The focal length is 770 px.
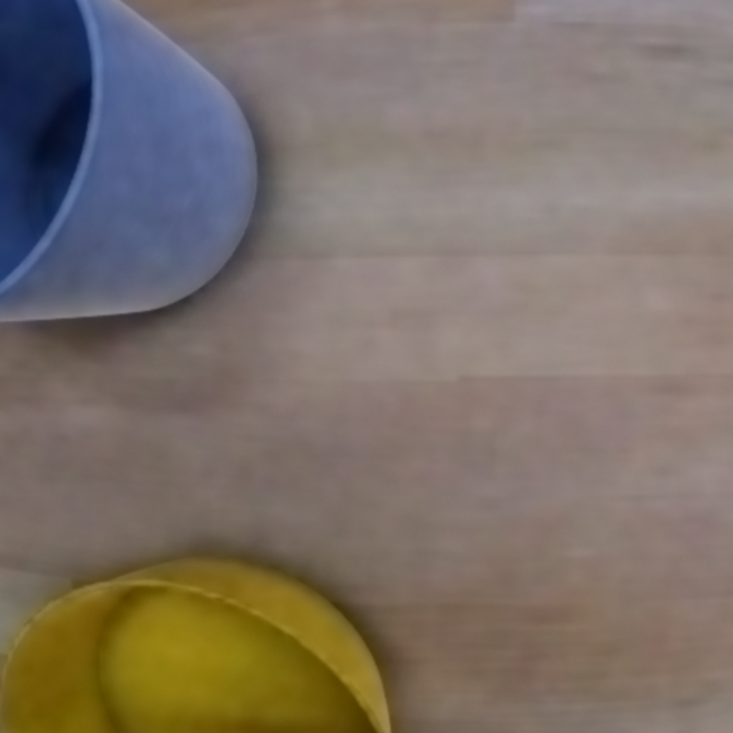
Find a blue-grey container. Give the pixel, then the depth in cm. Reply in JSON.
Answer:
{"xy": [0, 204], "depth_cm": 20.6}

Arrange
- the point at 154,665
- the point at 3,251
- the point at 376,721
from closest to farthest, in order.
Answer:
the point at 376,721 < the point at 3,251 < the point at 154,665

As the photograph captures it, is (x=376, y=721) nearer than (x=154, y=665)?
Yes

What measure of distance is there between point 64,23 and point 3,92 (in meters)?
0.031

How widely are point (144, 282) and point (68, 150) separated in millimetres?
80

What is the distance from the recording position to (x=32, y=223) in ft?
0.728

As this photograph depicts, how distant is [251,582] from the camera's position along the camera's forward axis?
19.9 centimetres

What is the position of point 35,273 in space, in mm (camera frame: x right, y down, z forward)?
(-58, -16, 126)

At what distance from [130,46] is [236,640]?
17.6 cm

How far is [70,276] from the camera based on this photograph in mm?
138

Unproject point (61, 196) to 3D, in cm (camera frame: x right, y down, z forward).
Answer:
(-9.6, -5.3, 22.3)

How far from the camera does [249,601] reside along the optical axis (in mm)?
183

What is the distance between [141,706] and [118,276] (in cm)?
15.9

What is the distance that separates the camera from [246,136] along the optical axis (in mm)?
203

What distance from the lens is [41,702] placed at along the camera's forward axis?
0.210 metres

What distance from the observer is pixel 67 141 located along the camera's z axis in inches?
8.72

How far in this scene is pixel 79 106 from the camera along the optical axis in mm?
220

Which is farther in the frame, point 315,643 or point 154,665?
point 154,665
